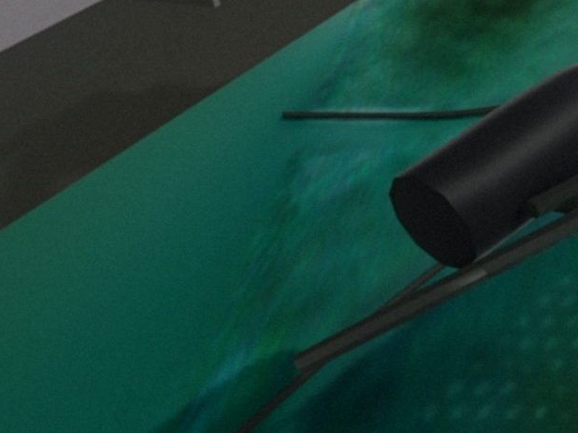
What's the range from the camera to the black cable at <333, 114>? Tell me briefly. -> Estimated at 0.282 m.
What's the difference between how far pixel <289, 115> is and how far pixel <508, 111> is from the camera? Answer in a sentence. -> Pixel <289, 115> is farther by 0.191 m.
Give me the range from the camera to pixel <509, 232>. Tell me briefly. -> Somewhere near 0.092 m.
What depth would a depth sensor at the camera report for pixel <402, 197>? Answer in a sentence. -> That's 0.100 m.
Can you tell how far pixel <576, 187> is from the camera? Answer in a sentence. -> The camera is 0.090 m from pixel <576, 187>.
